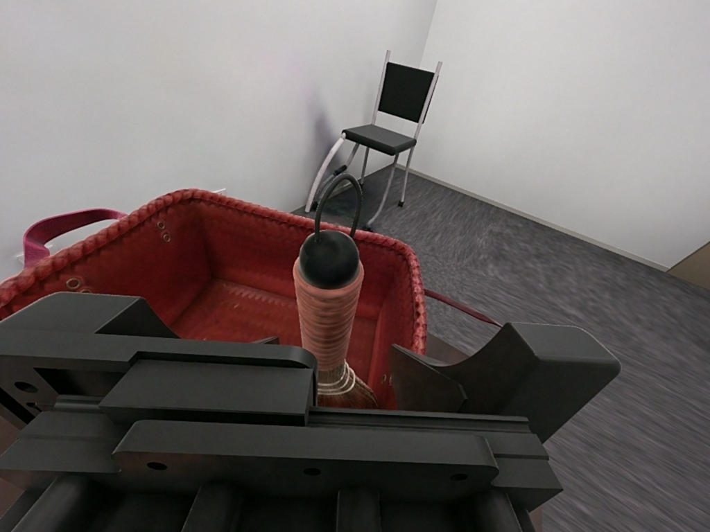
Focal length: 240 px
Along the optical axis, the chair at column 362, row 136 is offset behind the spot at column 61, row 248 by 32 inches.
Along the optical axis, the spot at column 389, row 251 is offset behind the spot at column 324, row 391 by 7 inches.
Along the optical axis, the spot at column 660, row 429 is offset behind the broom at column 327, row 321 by 41 inches.
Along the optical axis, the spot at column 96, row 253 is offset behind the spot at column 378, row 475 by 9 inches.
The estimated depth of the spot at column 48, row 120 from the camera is 29 inches.
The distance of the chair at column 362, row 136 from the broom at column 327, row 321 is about 74 inches.
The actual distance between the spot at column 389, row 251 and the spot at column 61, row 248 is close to 51 inches.
